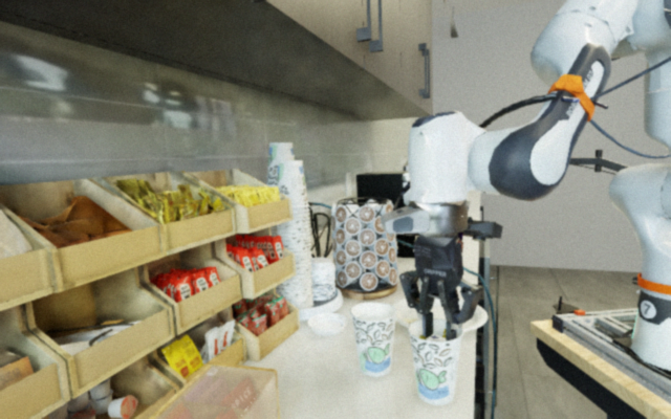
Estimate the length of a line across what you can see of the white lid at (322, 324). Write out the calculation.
Physical span ≈ 9.0 cm
Edge pixels: (308, 324), (345, 324)
Span in pixels = 345 - 308 = 37 px
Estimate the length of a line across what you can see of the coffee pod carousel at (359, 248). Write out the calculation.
Physical span ≈ 17.0 cm
Edge pixels: (333, 250), (393, 246)
Span in pixels = sqrt((393 - 333)^2 + (250 - 246)^2) = 60 px
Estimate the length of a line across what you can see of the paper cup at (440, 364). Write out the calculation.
Physical span ≈ 7.0 cm
Edge pixels: (413, 359), (457, 367)
Span in pixels = sqrt((457 - 413)^2 + (367 - 359)^2) = 45 px
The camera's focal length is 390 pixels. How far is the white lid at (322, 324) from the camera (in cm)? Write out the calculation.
Distance from the camera = focal length * physical span / span in pixels = 390 * 9.0 / 37 = 94.9 cm
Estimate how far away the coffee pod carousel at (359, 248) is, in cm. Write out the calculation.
Distance from the camera = focal length * physical span / span in pixels = 390 * 17.0 / 60 = 110.5 cm
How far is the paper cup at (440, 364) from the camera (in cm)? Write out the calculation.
Distance from the camera = focal length * physical span / span in pixels = 390 * 7.0 / 45 = 60.7 cm
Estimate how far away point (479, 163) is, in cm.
55.7
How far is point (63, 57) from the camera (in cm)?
61.2
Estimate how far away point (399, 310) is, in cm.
96.8
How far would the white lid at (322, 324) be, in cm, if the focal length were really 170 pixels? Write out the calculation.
Distance from the camera = focal length * physical span / span in pixels = 170 * 9.0 / 37 = 41.4 cm
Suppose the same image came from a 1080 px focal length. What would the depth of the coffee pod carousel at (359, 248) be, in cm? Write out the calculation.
Distance from the camera = focal length * physical span / span in pixels = 1080 * 17.0 / 60 = 306.0 cm
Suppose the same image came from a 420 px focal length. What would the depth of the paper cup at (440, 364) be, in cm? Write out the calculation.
Distance from the camera = focal length * physical span / span in pixels = 420 * 7.0 / 45 = 65.3 cm
